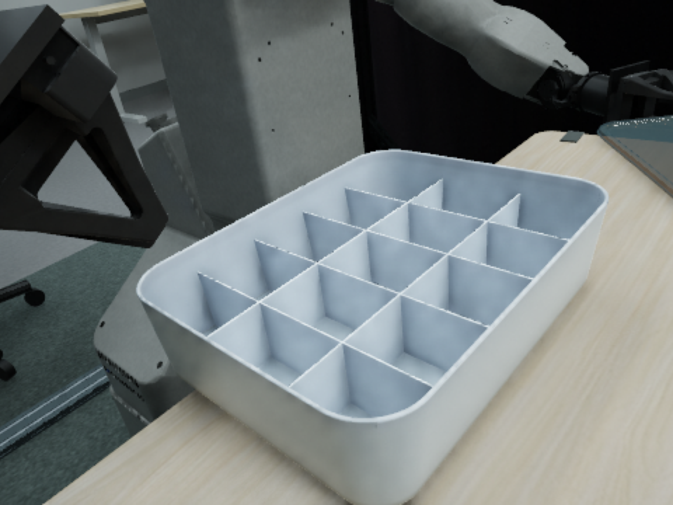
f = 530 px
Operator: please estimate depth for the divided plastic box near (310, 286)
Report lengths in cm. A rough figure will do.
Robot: approximately 41 cm
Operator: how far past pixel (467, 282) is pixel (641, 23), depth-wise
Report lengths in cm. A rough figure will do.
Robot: approximately 99 cm
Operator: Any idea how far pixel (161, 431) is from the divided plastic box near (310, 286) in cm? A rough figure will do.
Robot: approximately 15 cm
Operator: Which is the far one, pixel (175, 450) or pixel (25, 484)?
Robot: pixel (25, 484)
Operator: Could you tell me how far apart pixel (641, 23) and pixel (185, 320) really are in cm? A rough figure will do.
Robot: approximately 147 cm
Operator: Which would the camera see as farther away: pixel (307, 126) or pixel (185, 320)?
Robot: pixel (307, 126)
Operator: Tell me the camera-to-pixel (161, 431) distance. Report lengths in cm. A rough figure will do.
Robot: approximately 36 cm
